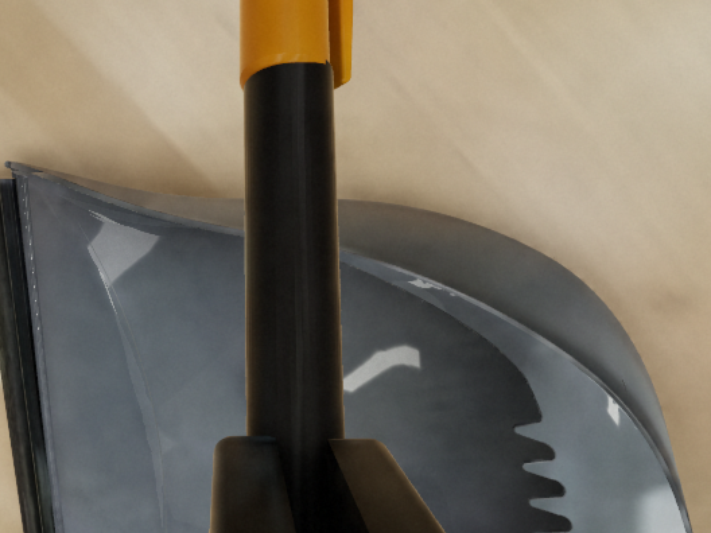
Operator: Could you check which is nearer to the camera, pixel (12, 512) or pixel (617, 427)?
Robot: pixel (617, 427)
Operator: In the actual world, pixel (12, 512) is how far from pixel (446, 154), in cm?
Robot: 20.0 centimetres
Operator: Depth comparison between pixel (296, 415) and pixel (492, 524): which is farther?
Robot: pixel (492, 524)
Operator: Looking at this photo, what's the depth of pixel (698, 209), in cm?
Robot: 22.1 centimetres
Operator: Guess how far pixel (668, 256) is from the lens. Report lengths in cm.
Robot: 22.4 centimetres
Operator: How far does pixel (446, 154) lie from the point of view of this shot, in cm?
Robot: 21.5 centimetres
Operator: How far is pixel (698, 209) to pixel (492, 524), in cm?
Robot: 11.4 centimetres
